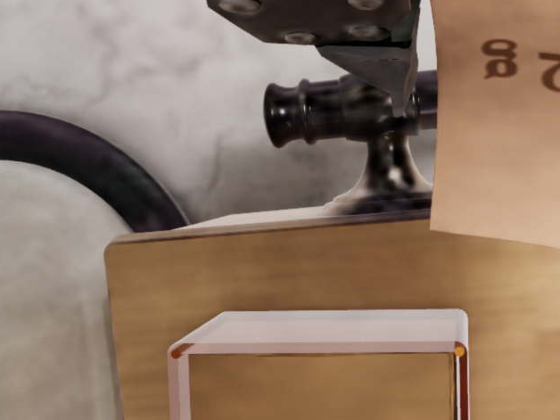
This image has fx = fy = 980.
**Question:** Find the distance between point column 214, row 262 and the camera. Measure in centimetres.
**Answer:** 31.0 centimetres

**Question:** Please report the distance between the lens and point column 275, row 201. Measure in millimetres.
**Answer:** 444 millimetres

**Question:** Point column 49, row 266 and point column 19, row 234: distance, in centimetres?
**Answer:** 1.4 centimetres

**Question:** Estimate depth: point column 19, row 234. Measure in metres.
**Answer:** 0.331 metres

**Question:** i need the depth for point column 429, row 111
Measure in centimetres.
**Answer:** 33.7 centimetres

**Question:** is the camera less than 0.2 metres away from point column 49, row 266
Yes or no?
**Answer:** No

